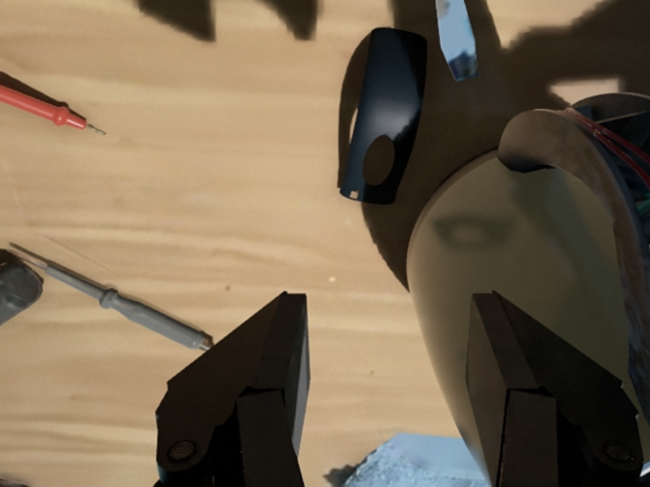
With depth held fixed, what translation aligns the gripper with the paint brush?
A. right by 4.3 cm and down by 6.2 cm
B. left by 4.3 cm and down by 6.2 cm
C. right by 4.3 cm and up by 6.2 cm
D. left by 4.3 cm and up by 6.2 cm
C.
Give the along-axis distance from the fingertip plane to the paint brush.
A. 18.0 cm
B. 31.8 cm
A.
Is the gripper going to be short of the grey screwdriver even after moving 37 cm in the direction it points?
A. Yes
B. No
B.
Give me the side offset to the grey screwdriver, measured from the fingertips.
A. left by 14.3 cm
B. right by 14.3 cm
A.
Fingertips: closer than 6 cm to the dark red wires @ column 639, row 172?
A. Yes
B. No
B.
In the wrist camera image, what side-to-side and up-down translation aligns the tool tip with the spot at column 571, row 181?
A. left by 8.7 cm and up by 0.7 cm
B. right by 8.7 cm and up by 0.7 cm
B.
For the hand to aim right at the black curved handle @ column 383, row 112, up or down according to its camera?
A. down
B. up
B.
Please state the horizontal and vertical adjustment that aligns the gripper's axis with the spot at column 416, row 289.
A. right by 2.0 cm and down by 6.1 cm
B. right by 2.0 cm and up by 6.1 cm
A.
